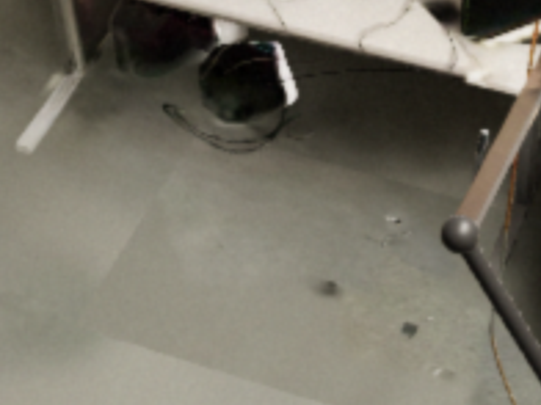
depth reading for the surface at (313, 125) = 4.20 m
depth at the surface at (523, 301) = 3.77 m
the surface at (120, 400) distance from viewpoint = 3.63 m
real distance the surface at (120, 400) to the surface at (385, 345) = 0.62 m
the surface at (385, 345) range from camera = 3.70 m
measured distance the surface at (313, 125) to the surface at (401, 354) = 0.78 m
